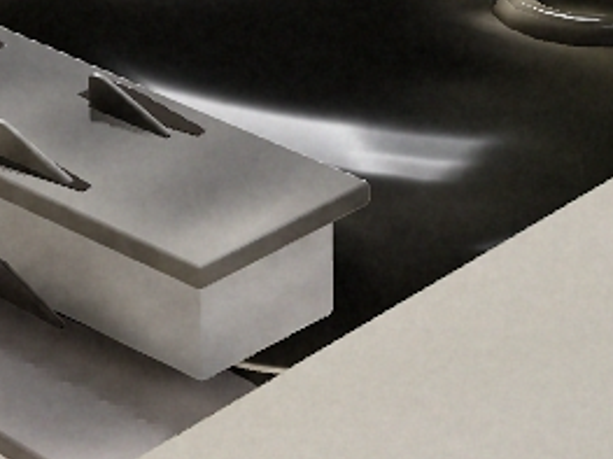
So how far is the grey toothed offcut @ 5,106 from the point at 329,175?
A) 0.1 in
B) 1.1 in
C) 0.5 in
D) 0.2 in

B

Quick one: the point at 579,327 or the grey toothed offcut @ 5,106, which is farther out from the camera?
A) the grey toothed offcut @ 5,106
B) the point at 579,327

A

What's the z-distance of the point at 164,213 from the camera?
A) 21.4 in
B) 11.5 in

B

